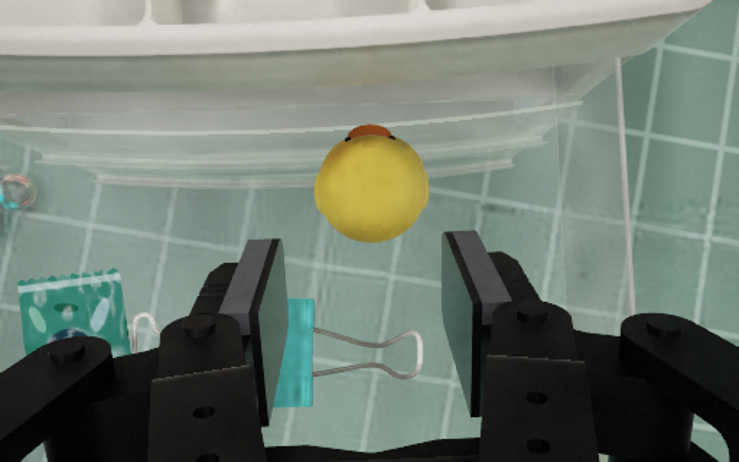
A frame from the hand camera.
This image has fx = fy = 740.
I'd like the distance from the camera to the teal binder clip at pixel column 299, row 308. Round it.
24 cm
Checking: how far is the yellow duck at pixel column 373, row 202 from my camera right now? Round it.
21 cm
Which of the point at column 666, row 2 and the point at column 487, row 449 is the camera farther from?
The point at column 666, row 2
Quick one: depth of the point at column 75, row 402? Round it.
10 cm
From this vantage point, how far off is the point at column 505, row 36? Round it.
16 cm
